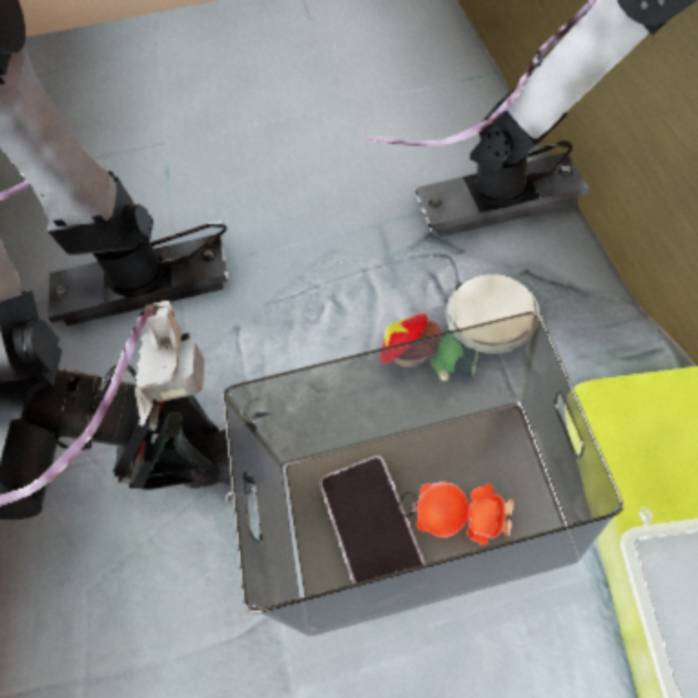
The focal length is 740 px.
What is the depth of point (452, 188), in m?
0.94
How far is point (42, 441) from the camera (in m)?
0.58
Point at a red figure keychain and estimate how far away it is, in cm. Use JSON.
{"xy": [440, 511], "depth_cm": 66.3}
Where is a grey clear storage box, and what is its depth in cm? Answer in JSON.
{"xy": [502, 369], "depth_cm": 72.4}
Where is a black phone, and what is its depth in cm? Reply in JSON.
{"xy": [359, 516], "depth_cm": 70.0}
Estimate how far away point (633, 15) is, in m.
0.62
